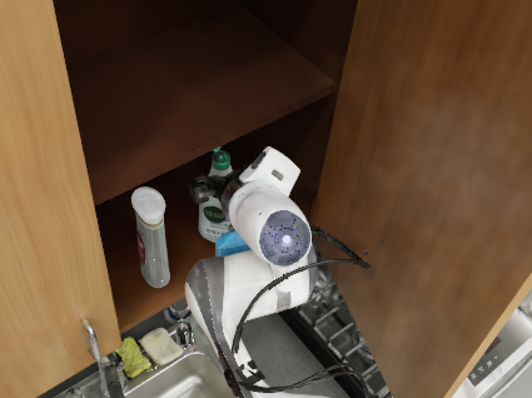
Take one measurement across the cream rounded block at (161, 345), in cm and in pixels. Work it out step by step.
Real size: about 7.2 cm
Opposite edges: (150, 356), (171, 337)
Size in pixels = sqrt((171 - 150)^2 + (356 - 337)^2) = 28 px
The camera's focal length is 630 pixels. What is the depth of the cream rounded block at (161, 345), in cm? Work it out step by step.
Distance = focal length * real size / size in pixels = 630 * 7.2 / 28 = 162.0 cm
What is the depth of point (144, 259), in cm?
111.5
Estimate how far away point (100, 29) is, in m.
1.012
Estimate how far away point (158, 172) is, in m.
0.895
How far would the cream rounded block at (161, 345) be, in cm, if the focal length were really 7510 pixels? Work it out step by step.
Distance = focal length * real size / size in pixels = 7510 * 7.2 / 28 = 1931.1 cm
